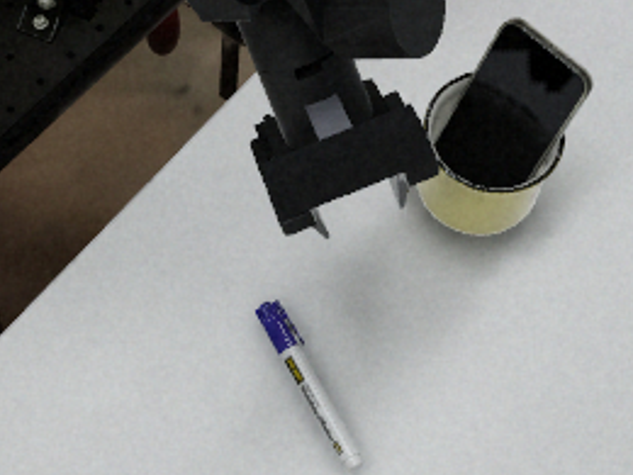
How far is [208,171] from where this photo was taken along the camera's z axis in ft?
4.005

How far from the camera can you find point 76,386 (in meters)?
1.143

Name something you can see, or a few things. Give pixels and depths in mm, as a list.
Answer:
- yellow mug [507, 208]: 1167 mm
- white marker pen [290, 359]: 1147 mm

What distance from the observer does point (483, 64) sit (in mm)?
1146

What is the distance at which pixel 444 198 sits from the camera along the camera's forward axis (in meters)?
1.174

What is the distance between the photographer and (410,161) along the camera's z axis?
0.931m

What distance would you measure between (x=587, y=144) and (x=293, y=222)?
1.131 ft

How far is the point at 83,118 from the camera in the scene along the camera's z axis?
6.709 ft

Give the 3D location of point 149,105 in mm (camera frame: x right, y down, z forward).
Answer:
(-207, -163, 2059)

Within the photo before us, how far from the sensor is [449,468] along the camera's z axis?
1.139m

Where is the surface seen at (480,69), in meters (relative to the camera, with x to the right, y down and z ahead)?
(0.112, -0.115, 1.149)

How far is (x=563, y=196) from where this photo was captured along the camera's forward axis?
4.050 feet
